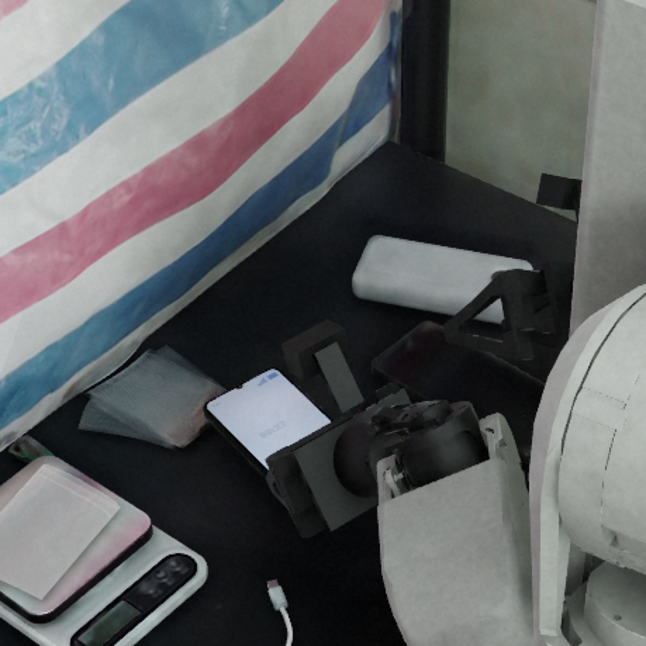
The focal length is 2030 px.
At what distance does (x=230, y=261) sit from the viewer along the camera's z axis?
181.2 centimetres

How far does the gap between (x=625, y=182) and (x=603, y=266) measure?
5.7 cm

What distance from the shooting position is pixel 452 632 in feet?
4.09

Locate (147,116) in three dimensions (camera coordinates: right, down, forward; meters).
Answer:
(-0.135, -0.159, 1.554)

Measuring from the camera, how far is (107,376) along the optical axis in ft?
5.66

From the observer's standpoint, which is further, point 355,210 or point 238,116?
point 355,210

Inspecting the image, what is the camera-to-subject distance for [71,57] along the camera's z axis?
145.9 centimetres

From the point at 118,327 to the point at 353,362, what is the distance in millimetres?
203

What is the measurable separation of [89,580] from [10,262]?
9.58 inches

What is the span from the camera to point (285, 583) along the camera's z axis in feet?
5.08

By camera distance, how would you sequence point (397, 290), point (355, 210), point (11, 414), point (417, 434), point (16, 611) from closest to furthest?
point (417, 434) < point (16, 611) < point (11, 414) < point (397, 290) < point (355, 210)

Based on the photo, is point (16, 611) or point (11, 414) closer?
point (16, 611)

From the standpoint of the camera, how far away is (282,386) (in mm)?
1640

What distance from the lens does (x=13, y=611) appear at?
1509 mm

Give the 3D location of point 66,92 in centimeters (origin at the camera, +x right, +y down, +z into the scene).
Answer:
(-18.6, -16.7, 146.8)

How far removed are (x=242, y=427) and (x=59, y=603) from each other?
0.21 m

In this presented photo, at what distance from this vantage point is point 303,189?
1.86 metres
